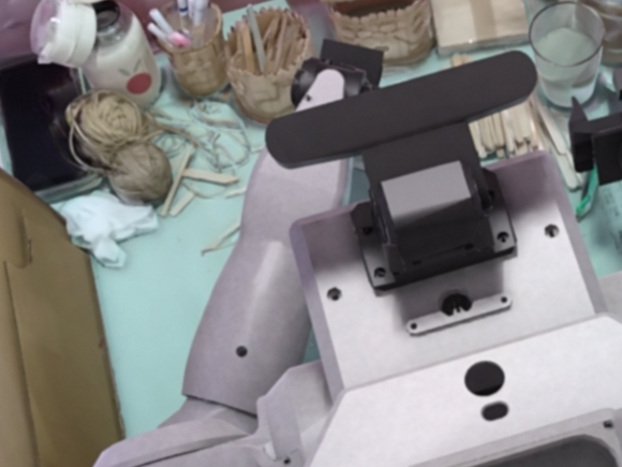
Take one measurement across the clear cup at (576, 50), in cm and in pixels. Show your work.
Real span ≈ 7.9 cm
Endpoints: (535, 62), (602, 44)
Apparent span = sqrt((602 - 535)^2 + (62 - 44)^2) = 69 px
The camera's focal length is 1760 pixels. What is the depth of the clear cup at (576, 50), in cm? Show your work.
Distance from the camera = focal length * real span / apparent span = 1760 * 7.9 / 69 = 201.5 cm
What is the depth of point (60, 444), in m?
1.703
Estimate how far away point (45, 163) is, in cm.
197.7
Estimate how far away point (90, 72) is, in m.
1.953
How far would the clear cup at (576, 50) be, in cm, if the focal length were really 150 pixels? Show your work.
Distance from the camera = focal length * real span / apparent span = 150 * 7.9 / 69 = 17.2 cm
